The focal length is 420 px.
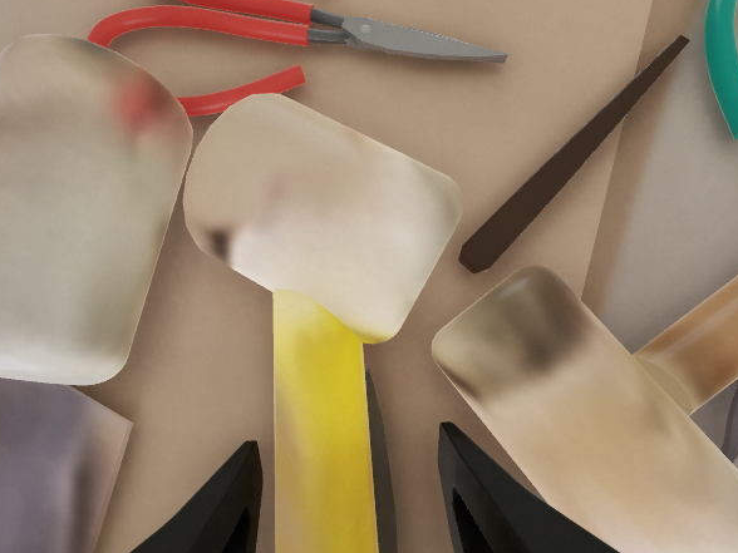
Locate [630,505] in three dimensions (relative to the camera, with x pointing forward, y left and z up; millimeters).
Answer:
(85, -52, -46)

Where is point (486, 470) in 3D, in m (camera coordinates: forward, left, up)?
(0.080, -0.022, -0.037)

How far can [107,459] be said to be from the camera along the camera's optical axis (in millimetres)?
114

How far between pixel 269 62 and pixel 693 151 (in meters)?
0.16

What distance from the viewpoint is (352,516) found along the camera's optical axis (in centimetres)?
8.7

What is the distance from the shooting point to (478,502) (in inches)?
3.03

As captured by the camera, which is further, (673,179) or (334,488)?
(673,179)

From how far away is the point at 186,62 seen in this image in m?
0.16

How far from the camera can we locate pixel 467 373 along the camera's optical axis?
0.10 m

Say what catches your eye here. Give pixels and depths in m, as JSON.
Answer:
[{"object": "teal handled mallet", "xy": [78, 268], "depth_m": 0.091}, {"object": "dark thin rod", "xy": [516, 208], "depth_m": 0.137}, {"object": "red handled scissors", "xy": [257, 28], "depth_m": 0.154}]

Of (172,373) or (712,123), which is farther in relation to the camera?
(712,123)

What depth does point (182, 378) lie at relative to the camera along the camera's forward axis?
4.91 inches

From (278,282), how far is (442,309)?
0.184 feet

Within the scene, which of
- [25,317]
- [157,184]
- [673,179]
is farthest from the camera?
[673,179]

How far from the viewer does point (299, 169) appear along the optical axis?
0.297 feet

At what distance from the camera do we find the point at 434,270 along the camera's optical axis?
13.6 cm

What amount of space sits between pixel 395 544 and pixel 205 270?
0.319 feet

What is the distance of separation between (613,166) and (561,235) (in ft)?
0.11
